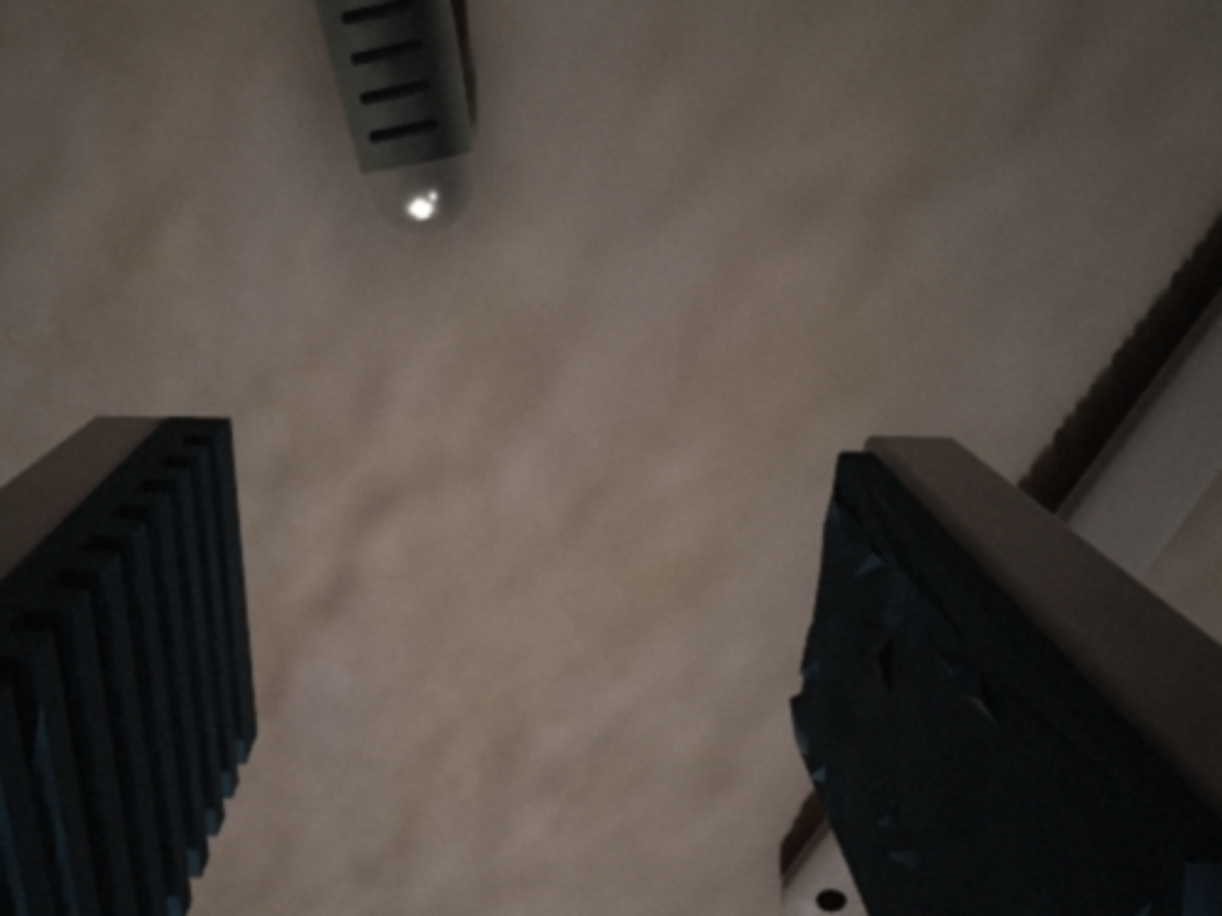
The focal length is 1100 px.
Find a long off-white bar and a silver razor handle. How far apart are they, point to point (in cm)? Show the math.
Long off-white bar: at (1206, 375), depth ≈ 12.1 cm
Silver razor handle: at (397, 108), depth ≈ 10.8 cm
Difference across the image ≈ 9.1 cm
Depth difference = 12.1 − 10.8 = 1.3 cm
Straight-line distance = √(difference across the image² + depth difference²) = √(9.1² + 1.3²) = 9.2 cm
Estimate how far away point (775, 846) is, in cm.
15.7
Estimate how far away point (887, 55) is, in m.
0.116
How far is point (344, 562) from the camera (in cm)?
14.1
